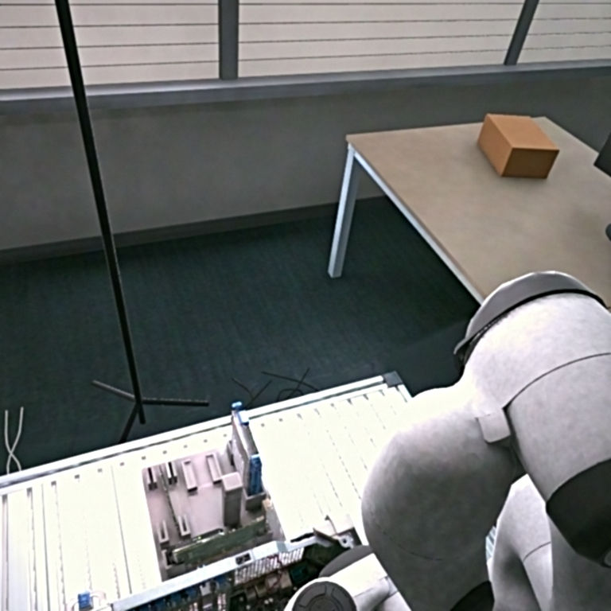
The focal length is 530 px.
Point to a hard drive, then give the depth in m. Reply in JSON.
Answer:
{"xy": [242, 433], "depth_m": 0.898}

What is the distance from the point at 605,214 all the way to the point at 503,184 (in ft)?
1.279

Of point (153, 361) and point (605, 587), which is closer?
point (605, 587)

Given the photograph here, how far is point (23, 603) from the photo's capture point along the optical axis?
0.820m

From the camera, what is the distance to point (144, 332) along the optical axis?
7.708ft

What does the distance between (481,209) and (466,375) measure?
1660 mm

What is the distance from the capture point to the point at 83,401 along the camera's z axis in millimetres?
2063

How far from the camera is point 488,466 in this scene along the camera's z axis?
36.5cm

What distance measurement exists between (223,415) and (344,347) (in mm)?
641

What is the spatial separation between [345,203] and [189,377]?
1.046 meters

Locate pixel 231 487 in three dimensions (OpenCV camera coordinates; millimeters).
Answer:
(-116, 286, 835)

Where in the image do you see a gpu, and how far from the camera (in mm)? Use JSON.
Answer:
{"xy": [201, 543], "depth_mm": 829}

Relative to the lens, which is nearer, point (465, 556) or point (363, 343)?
point (465, 556)

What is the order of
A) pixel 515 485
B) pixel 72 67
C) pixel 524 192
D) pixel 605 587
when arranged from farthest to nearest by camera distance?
pixel 524 192 → pixel 72 67 → pixel 515 485 → pixel 605 587

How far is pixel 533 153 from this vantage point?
6.800 ft

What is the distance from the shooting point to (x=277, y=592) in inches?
33.26

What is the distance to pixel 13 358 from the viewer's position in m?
2.178

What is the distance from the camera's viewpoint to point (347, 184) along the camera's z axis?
2.387 m

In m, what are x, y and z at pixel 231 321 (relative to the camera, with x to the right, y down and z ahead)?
(-0.344, 0.075, 2.452)

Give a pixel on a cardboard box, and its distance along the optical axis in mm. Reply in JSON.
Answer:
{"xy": [510, 141], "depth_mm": 2083}
